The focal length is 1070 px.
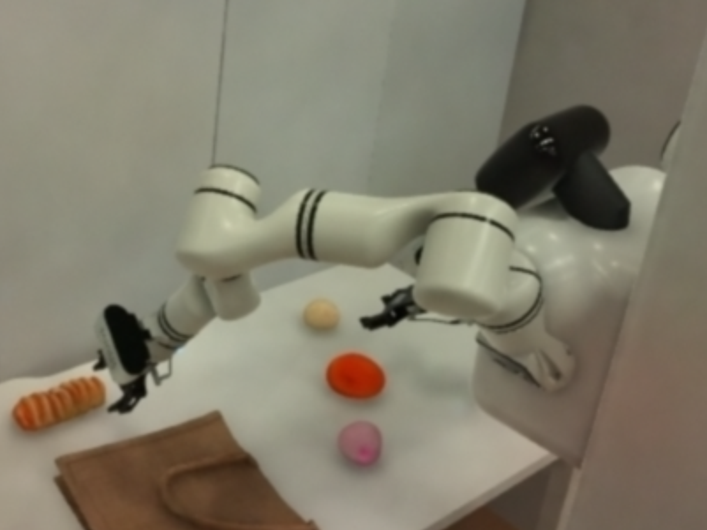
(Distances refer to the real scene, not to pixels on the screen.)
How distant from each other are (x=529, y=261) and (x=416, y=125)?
3.528 feet

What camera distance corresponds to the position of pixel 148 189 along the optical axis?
1.665 meters

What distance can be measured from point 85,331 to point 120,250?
14.5 centimetres

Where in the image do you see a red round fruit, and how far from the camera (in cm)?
(367,381), 168.9 cm

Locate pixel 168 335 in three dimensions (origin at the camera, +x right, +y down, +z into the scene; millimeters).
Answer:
(-235, 90, 1341)

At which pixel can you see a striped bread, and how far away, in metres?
(30,419), 1.505 metres

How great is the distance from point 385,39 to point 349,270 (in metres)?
0.453

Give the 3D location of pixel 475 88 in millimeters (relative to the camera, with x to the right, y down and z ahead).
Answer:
(249, -362, 2200)

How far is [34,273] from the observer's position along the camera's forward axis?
157.4 centimetres

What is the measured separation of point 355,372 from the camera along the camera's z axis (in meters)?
1.695

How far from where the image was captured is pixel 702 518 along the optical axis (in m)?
1.090

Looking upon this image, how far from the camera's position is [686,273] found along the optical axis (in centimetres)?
102.5

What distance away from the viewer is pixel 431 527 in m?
1.482

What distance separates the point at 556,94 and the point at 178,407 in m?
1.064

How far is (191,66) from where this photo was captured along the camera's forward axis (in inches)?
63.78

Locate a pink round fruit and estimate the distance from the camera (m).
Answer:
(358, 442), 1.545 m

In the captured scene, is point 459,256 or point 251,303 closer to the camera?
point 459,256

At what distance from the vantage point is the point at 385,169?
6.880 feet

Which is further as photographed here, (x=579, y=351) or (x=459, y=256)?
(x=579, y=351)

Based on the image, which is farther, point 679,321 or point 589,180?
point 589,180
